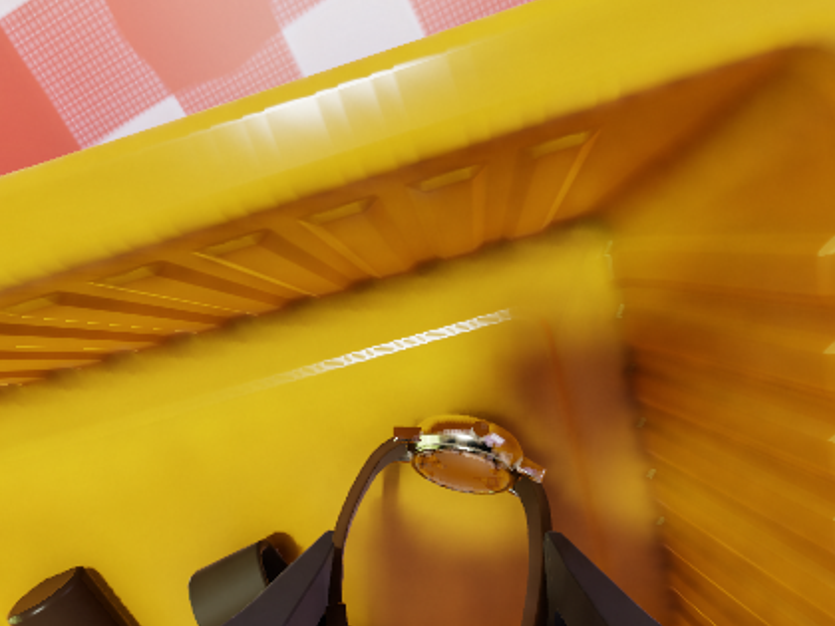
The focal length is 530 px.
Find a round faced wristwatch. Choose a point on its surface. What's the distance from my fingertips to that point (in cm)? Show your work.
Where the fingertips would meet: pixel (441, 555), depth ≈ 10.9 cm
Round faced wristwatch: pixel (440, 454), depth ≈ 11.0 cm
Ahead = object depth - fingertip depth = 11.0 - 10.9 = 0.1 cm
Right of the fingertips ≈ 0.0 cm
Down from the fingertips ≈ -2.1 cm
Total distance = sqrt(ahead^2 + right^2 + down^2) = sqrt(0.1^2 + 0.0^2 + (-2.1)^2) = 2.1 cm
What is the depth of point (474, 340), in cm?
12.5
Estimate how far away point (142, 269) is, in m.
0.07
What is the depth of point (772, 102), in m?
0.07
